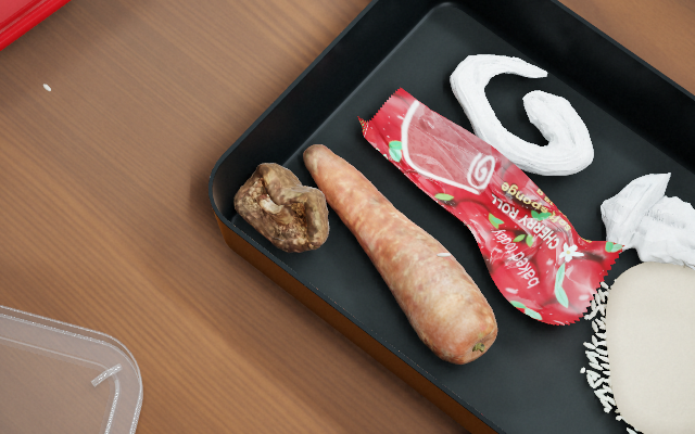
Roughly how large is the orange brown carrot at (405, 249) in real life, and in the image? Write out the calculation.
True size ≈ 11.0 cm
Edge pixels: (345, 160), (478, 357)
Size in the image = √((478 − 345)² + (357 − 160)²) = 238 px
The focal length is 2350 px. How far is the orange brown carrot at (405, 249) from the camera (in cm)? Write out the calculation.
Depth = focal length × true size / size in the image = 2350 × 11.0 / 238 = 108.6 cm
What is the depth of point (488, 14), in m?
1.114
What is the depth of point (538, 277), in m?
1.041
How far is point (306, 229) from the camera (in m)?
1.050
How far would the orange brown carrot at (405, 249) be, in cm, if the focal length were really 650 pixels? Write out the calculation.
Depth = focal length × true size / size in the image = 650 × 11.0 / 238 = 30.0 cm
